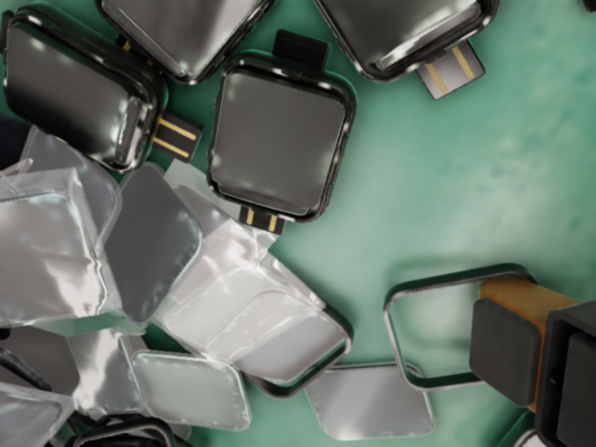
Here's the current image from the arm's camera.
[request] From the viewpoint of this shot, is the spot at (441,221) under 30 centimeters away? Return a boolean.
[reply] true
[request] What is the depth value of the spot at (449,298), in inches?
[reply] It's 7.0 inches away.
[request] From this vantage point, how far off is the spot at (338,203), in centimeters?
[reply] Estimated at 16.9 centimeters.
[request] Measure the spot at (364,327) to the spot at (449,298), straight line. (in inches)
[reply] roughly 1.1 inches
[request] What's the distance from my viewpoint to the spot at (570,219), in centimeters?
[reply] It's 15.6 centimeters away.
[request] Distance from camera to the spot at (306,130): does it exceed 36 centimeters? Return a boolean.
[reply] false
